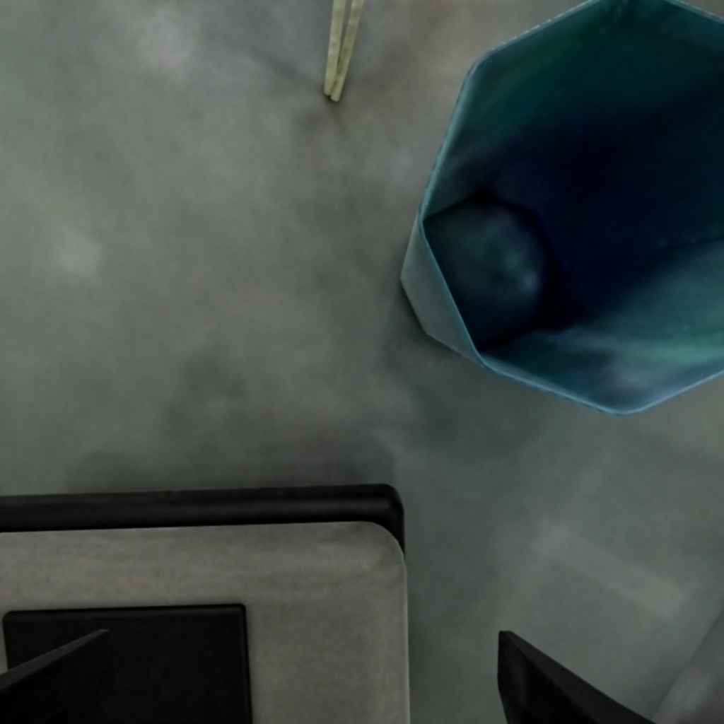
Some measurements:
Prompt: Can you tell how far the yellow wire chair at <336, 90> is from the camera?
Response: Approximately 18.8 inches.

Prompt: Can you tell how far the spot at <18, 427> is from the camera?
Response: Approximately 20.7 inches.

Prompt: Can you tell how far the spot at <64, 568> is from the camera?
Response: Approximately 13.6 inches.

